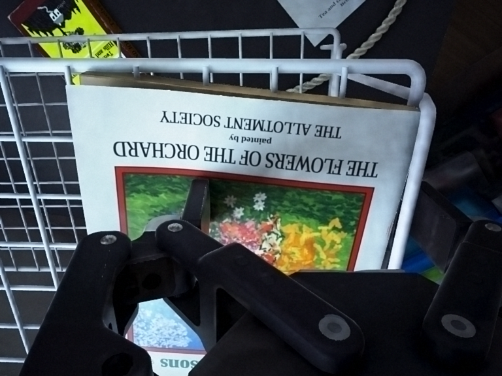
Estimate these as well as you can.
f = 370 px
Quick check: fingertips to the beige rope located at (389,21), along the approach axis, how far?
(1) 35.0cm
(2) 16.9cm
1
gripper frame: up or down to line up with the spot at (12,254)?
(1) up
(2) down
2
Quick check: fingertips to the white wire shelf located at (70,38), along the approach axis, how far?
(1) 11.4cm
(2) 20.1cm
2
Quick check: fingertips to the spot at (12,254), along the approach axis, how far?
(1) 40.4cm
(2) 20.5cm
2
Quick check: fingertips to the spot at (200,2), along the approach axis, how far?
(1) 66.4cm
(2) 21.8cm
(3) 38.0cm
3
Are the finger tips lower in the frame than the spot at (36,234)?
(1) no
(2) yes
1
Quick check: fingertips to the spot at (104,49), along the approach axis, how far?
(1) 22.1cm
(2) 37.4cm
2
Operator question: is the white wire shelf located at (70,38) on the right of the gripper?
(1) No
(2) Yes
1
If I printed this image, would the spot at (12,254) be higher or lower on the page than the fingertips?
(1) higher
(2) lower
2
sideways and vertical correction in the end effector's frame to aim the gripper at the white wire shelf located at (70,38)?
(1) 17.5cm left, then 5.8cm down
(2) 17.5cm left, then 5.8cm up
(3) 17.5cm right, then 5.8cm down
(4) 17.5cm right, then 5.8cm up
2
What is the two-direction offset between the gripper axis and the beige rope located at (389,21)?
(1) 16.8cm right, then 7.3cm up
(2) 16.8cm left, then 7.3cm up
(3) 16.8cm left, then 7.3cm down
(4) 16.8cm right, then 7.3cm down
1
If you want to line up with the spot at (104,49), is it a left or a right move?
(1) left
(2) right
1
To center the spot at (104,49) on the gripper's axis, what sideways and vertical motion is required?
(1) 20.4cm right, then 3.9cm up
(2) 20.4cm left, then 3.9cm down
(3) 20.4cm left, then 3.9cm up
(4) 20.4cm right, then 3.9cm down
3
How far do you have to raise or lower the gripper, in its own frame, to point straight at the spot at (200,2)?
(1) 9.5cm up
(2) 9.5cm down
1
